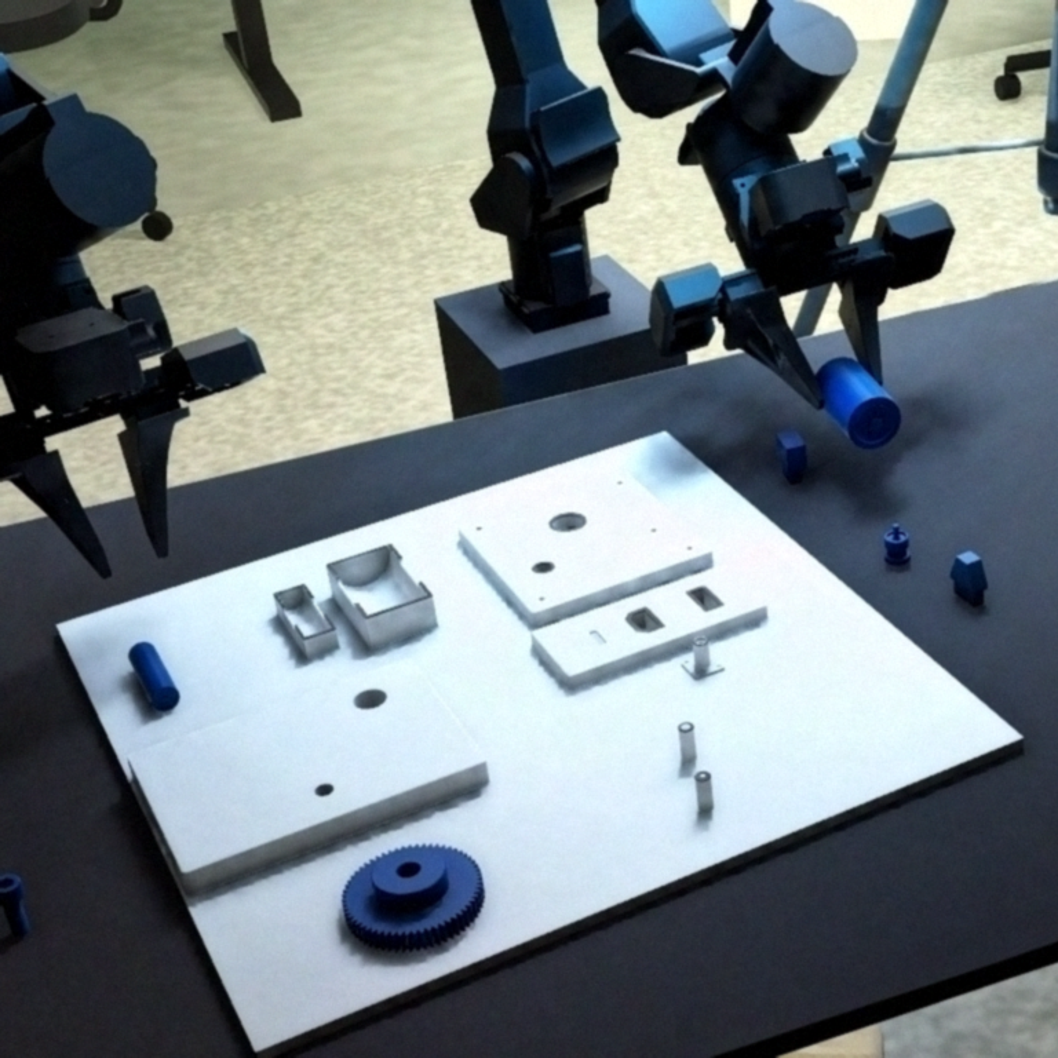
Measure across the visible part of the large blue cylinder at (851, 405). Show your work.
Real size ≈ 3.3 cm
Endpoints: (834, 421), (878, 384)
Size in the image = √((878 − 834)² + (421 − 384)²) = 57 px
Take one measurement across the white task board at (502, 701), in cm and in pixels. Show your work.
Real size ≈ 38.5 cm
Endpoints: (156, 844), (826, 568)
Size in the image = √((826 − 156)² + (844 − 568)²) = 725 px
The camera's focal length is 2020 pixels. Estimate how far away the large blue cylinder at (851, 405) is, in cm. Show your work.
Distance from the camera = focal length × real size / size in the image = 2020 × 3.3 / 57 = 116.9 cm
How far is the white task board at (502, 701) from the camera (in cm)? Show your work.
Distance from the camera = focal length × real size / size in the image = 2020 × 38.5 / 725 = 107.3 cm
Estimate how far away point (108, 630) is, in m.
1.119
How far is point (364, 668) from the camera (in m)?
1.066
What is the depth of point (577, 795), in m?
0.958
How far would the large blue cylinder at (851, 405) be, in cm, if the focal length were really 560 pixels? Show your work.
Distance from the camera = focal length × real size / size in the image = 560 × 3.3 / 57 = 32.4 cm
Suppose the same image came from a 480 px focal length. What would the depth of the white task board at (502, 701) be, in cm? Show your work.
Distance from the camera = focal length × real size / size in the image = 480 × 38.5 / 725 = 25.5 cm
